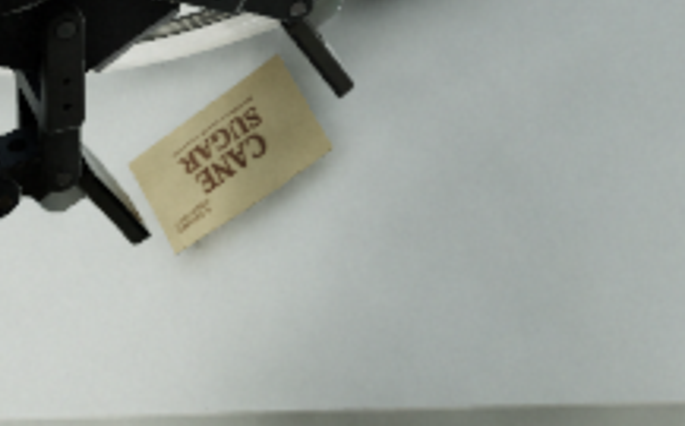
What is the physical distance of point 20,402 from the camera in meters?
1.080

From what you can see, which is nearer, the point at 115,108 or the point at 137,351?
the point at 137,351

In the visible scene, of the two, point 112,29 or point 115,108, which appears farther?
point 115,108

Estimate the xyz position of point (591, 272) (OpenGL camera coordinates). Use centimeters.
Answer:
(7.2, -1.7, -100.0)

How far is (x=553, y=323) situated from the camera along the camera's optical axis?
39.19 inches

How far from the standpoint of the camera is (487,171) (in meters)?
1.042

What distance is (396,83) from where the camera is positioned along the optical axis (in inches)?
42.59

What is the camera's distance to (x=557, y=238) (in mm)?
1013

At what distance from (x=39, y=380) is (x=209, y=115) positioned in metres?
0.103

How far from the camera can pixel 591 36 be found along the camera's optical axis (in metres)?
1.053

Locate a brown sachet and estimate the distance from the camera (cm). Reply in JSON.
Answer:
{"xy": [228, 134], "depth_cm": 109.5}

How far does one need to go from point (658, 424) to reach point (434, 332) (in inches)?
3.10

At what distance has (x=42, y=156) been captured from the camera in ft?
3.247

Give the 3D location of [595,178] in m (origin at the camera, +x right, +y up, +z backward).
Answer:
(0.074, 0.010, -1.020)

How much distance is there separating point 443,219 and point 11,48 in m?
0.153

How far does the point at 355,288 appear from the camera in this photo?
1.040 metres

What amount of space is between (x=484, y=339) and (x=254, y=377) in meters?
0.077
